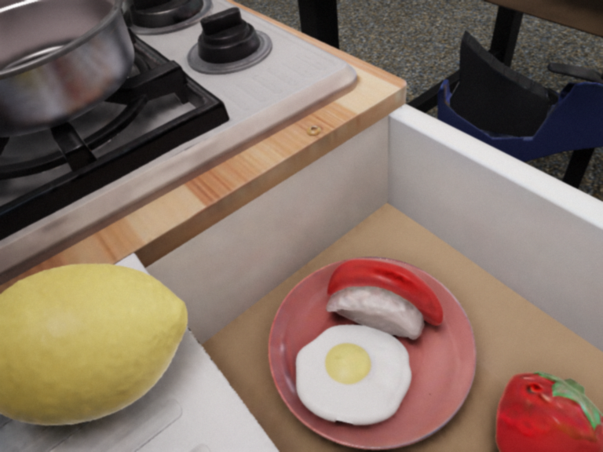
> So how far away from us is the lemon near 86,312 in this picture? I need it in cm. Digits only.
11.9
> Estimate depth: the white fried egg near 355,391. I need it in cm. Digits only.
21.1
> What depth does the camera see the spot at pixel 436,100 at? I need it in cm. Digits only.
86.4
> Pick the nearer of the black stove knob near 239,39 and the spot at pixel 279,391.
spot at pixel 279,391
> So how far away from us is the spot at pixel 20,147 in this picture? I need it in cm. Digits only.
21.8
> How far off is the spot at pixel 9,317 from whoever took this picture? I need it in cm. Digits only.
11.8
> Which has the larger distance to the camera, the spot at pixel 223,394 or the spot at pixel 557,91?
spot at pixel 557,91
